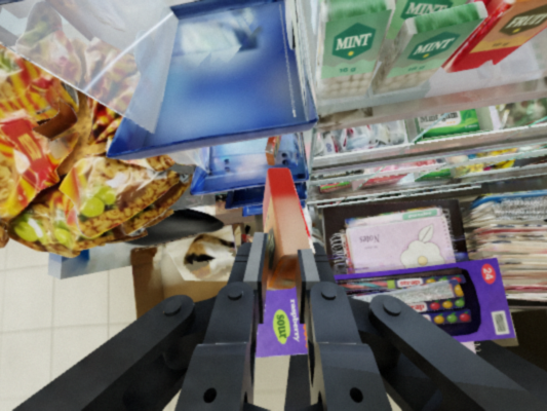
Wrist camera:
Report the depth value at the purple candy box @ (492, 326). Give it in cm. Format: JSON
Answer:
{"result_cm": 38.4}
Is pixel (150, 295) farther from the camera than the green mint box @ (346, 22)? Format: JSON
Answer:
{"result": true}
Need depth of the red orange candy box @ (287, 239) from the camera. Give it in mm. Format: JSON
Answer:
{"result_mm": 100}
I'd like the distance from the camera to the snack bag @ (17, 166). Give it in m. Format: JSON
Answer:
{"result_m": 0.328}
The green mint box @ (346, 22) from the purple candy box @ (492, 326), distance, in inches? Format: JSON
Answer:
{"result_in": 21.6}
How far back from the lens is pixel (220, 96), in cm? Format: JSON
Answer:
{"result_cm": 22.0}
